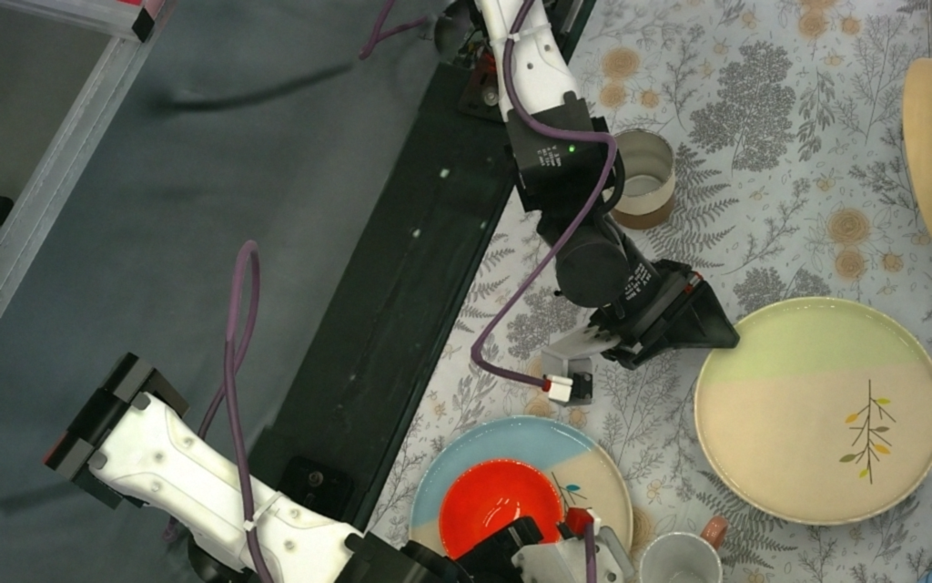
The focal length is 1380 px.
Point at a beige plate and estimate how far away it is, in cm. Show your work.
Position in the image: (799, 409)
Opposite edges: (812, 296), (812, 524)
Apparent span = 524 - 296 = 228 px
Actual span ≈ 20.7 cm
Depth = focal length * actual span / apparent span = 1380 * 20.7 / 228 = 125.3 cm
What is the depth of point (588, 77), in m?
1.476
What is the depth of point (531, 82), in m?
1.094
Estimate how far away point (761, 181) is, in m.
1.387
